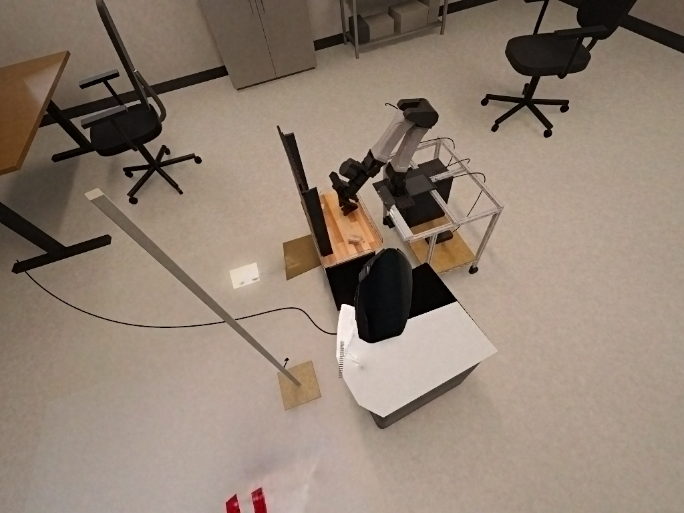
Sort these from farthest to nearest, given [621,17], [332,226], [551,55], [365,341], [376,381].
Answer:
[551,55] → [621,17] → [332,226] → [365,341] → [376,381]

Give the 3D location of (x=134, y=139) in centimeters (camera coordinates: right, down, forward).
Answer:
(-137.8, -77.4, 205.7)

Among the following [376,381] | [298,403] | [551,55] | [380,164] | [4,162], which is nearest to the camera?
[376,381]

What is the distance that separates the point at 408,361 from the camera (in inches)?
41.39

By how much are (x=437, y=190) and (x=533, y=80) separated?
4.808 feet

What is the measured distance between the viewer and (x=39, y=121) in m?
1.848

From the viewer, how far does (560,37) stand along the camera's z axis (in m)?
1.758

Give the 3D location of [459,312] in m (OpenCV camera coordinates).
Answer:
(0.428, 0.205, 1.125)

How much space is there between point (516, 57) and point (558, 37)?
0.342m

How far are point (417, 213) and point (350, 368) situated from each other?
3.130 ft

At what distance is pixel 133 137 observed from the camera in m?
2.065

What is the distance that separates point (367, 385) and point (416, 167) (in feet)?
3.292

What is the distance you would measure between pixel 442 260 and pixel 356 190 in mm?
660

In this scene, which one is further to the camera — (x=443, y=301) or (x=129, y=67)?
(x=129, y=67)

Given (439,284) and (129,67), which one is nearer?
(439,284)

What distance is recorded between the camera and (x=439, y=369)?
102.5cm

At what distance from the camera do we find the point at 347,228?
134.5 cm

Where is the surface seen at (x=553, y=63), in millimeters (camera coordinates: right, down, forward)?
(1357, -1237, 1988)

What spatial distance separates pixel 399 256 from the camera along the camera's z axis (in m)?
1.128

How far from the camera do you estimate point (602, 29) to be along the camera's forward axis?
5.710ft

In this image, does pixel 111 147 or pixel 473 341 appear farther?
pixel 111 147

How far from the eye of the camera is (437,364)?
1035mm

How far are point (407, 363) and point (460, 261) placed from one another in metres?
0.765
